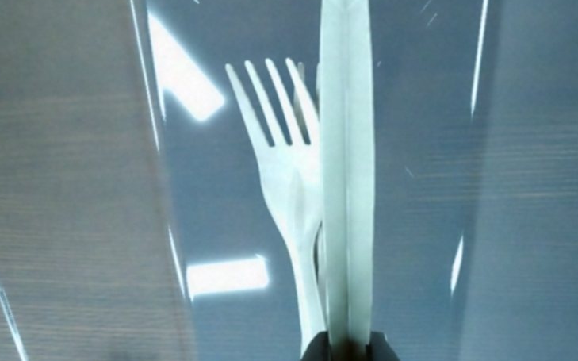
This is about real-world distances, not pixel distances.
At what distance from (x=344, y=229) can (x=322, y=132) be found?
22 mm

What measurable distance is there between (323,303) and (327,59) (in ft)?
0.343

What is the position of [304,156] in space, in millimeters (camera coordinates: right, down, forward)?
(5, -8, 120)

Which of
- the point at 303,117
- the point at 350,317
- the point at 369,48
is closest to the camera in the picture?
the point at 369,48

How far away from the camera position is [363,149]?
0.221ft

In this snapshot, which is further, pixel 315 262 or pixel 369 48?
pixel 315 262

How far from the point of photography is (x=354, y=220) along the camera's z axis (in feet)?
0.243

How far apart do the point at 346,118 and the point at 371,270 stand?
0.032m

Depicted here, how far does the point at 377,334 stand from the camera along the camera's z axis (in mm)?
86

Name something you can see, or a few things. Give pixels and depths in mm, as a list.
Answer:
- white fork [345, 330]: 83 mm

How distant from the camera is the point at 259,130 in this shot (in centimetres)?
11.5

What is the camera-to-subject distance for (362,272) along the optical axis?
0.076 metres

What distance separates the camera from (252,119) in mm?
112

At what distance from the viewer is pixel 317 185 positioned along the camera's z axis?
0.398ft

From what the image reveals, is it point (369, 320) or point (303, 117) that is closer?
point (369, 320)

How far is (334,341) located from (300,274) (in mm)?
46

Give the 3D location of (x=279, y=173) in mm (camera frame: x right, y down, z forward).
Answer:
(-3, -3, 126)

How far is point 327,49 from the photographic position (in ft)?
0.204
